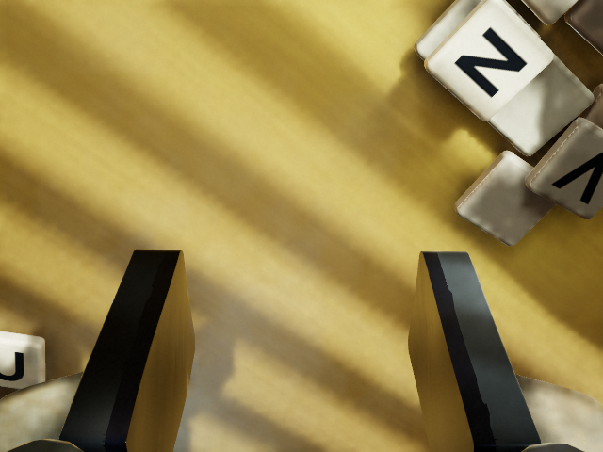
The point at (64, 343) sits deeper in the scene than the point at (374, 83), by 1.6 in.
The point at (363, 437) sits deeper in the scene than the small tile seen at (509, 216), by 1.9 in.
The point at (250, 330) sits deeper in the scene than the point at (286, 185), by 1.0 in.
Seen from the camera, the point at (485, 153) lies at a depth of 5.7 in.
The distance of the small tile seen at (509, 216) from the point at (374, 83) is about 1.8 in.
